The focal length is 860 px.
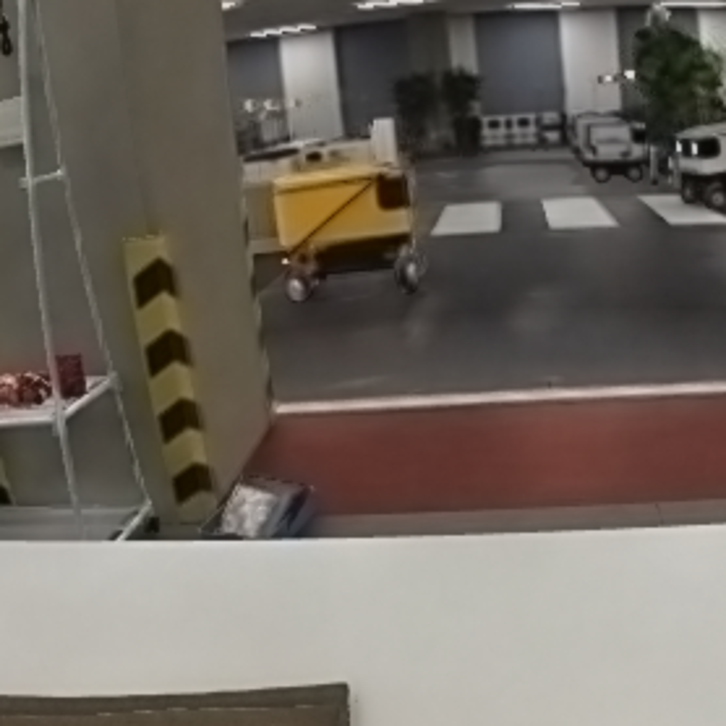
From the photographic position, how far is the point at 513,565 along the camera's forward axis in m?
0.456

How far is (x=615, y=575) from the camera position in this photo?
432 millimetres

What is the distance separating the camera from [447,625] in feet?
1.348

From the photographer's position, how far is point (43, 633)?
1.451ft

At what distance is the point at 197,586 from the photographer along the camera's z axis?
0.475 m

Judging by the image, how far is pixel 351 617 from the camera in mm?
428

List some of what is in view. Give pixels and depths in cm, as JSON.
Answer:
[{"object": "rack", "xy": [56, 413], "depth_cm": 193.6}]

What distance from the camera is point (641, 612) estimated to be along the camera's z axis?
397mm
